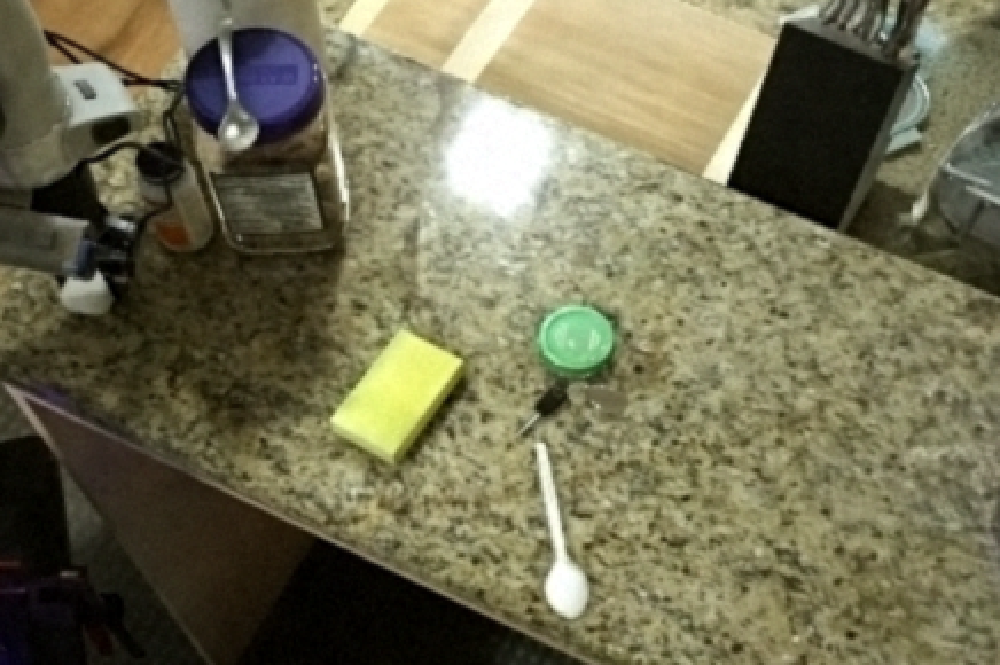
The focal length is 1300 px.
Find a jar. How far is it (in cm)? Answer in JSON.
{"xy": [310, 214], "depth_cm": 118.2}
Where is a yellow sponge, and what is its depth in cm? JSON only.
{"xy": [404, 402], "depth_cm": 114.6}
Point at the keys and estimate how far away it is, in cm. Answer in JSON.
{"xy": [597, 393], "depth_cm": 117.7}
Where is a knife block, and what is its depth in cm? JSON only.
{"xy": [861, 76], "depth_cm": 124.8}
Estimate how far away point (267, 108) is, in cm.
108.5
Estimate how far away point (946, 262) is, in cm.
139.8
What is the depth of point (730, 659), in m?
1.080
